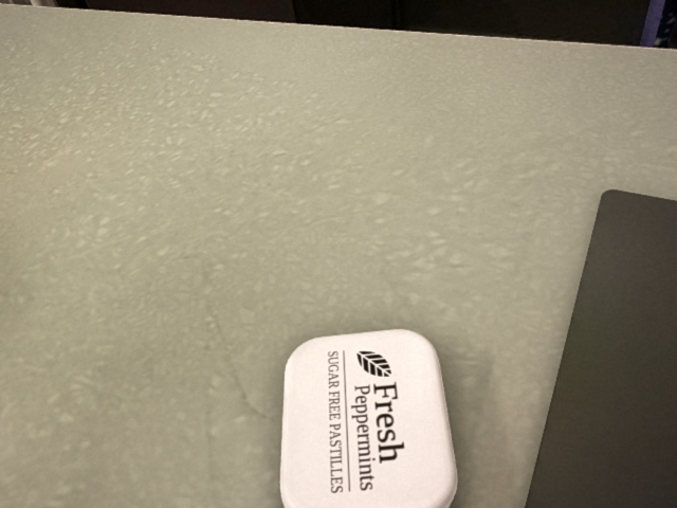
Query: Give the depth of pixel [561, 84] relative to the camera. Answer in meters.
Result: That's 0.305 meters.
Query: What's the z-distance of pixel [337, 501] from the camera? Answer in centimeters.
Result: 16.4 centimeters.
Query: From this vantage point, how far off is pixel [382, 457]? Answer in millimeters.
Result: That's 170 millimeters.
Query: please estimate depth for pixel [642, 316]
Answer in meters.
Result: Estimated at 0.205 meters.
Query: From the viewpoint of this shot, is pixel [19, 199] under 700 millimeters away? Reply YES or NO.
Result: YES.
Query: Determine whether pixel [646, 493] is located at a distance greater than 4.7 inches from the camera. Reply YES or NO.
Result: YES.
